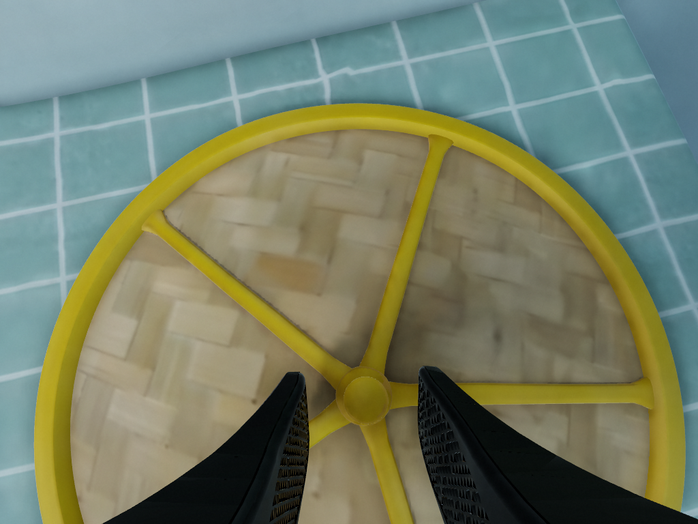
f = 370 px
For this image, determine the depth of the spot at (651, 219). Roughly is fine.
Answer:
around 18 cm
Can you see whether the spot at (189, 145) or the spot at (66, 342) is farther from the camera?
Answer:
the spot at (189, 145)
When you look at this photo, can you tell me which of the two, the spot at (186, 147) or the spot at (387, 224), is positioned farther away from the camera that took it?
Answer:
the spot at (186, 147)
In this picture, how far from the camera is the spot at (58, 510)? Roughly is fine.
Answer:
around 13 cm
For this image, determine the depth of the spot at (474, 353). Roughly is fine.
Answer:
around 13 cm
